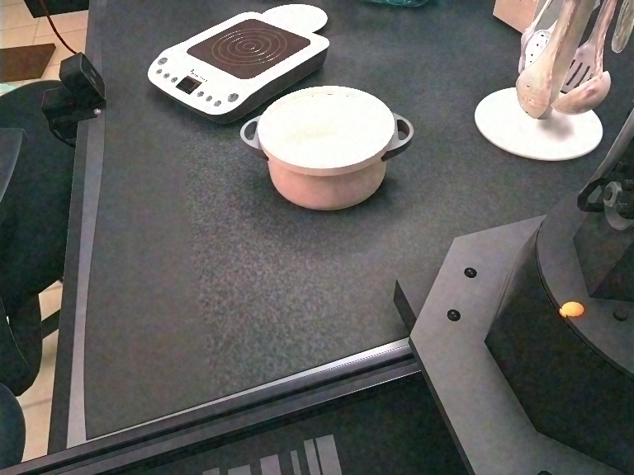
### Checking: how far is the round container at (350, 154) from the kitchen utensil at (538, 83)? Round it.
Roughly 18 centimeters

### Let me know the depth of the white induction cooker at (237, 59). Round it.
Roughly 52 centimeters

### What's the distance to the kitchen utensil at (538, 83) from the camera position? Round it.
Roughly 40 centimeters

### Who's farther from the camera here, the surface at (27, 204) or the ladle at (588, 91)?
The surface at (27, 204)

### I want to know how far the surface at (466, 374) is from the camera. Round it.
Roughly 25 centimeters

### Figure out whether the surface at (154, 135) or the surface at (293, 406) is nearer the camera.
The surface at (293, 406)

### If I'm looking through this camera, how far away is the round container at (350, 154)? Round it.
Roughly 44 centimeters

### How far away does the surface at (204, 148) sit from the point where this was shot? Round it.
Roughly 47 centimeters

